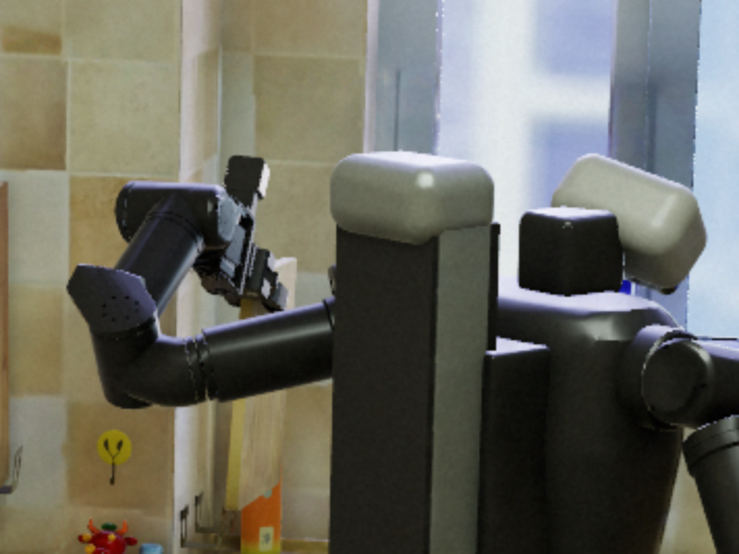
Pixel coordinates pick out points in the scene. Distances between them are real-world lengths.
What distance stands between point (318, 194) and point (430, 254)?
1216 millimetres

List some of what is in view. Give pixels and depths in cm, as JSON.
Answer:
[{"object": "small red toy", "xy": [102, 546], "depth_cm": 388.9}, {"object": "long pale board", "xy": [260, 426], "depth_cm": 383.4}]

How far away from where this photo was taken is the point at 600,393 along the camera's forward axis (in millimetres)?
3007

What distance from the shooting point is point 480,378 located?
297.6 centimetres

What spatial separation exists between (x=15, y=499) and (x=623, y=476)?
1200 mm

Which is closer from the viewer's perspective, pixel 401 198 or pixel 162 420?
pixel 401 198

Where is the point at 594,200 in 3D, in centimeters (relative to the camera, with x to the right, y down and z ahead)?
(23.6, -8.1, 315.1)

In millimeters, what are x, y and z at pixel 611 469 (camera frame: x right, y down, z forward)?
(244, 195, 3022)

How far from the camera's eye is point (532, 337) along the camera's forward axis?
3034 millimetres

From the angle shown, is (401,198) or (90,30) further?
(90,30)

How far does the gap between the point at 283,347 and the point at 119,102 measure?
0.721m

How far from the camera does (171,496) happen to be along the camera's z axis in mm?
3938

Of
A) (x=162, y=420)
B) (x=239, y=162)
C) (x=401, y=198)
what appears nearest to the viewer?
(x=401, y=198)

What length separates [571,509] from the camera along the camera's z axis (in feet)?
9.961

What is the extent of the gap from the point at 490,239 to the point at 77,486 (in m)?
1.160

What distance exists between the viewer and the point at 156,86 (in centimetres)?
385.8

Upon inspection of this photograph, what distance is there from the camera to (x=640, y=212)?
312.6cm

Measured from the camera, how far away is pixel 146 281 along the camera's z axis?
337.0cm
